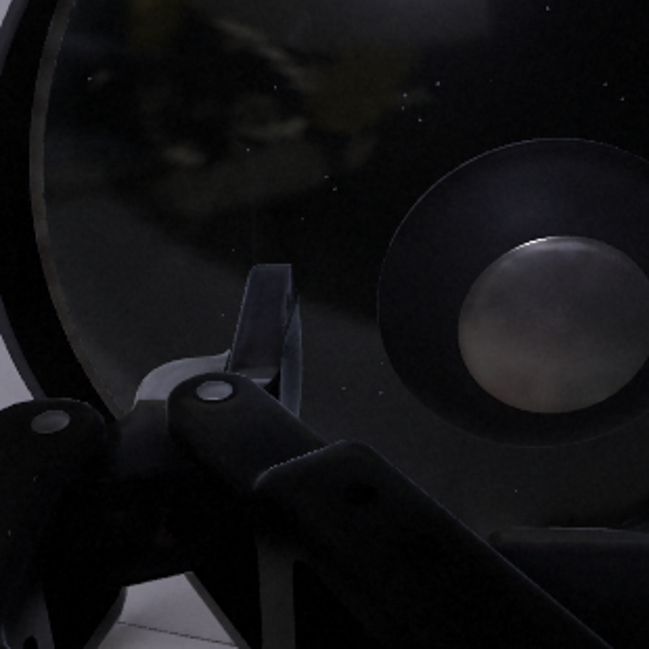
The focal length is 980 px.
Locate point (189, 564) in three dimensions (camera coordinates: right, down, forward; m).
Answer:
(-0.016, 0.028, 0.118)

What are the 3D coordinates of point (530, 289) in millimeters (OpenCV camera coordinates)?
(30, -5, 145)

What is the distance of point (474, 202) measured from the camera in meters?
0.145

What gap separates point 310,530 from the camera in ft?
0.290

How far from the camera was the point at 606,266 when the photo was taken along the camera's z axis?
0.472 ft

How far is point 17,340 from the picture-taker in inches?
8.14

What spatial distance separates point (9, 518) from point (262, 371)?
3.9 cm

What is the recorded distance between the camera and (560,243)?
0.143m

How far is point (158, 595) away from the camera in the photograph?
1.246ft

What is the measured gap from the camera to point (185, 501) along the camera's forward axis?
113 mm

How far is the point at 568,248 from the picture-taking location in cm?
14.3

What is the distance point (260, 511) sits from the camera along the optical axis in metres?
0.097

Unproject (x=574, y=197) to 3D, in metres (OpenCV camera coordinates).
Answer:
(0.036, -0.019, 0.143)
